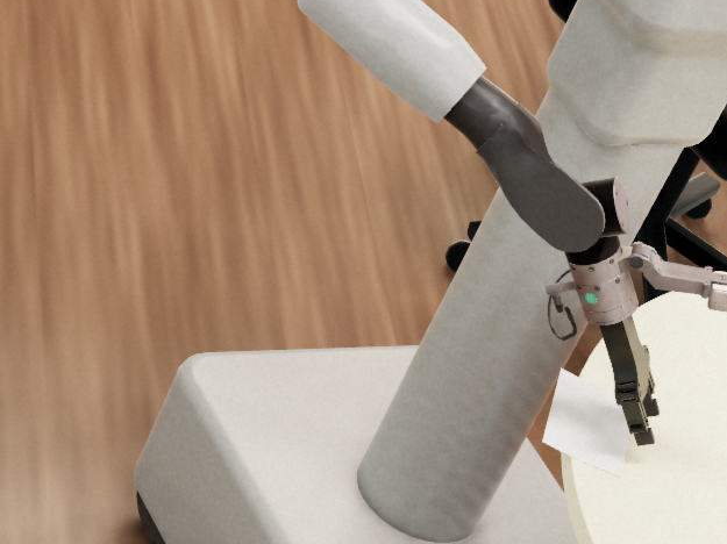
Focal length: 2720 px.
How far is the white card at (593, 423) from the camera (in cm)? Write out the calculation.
Physical size ≈ 9.0 cm
Edge pixels: (551, 405), (629, 440)
Apparent size = sqrt((629 - 551)^2 + (440 - 405)^2) = 85 px
Distance = focal length * physical size / apparent size = 2720 * 9.0 / 85 = 288.0 cm
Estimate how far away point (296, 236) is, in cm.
430.0
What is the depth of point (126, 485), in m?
3.672
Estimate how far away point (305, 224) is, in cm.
433.7
